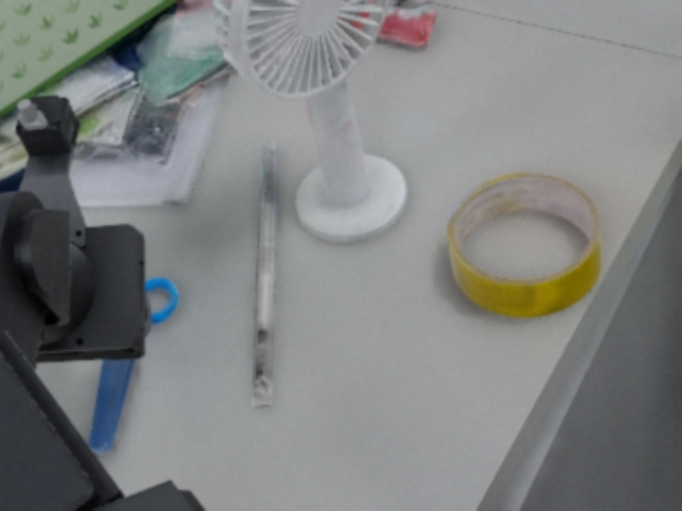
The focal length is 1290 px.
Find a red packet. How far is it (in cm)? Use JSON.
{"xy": [411, 32], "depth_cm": 91.7}
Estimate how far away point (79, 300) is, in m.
0.65
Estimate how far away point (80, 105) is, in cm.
93.3
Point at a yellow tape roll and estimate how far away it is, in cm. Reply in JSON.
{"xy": [523, 188], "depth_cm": 78.4}
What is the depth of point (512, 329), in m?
0.74
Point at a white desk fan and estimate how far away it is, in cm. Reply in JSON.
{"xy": [302, 55], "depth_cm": 72.8}
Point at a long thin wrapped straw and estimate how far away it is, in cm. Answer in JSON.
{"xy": [269, 261], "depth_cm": 81.5}
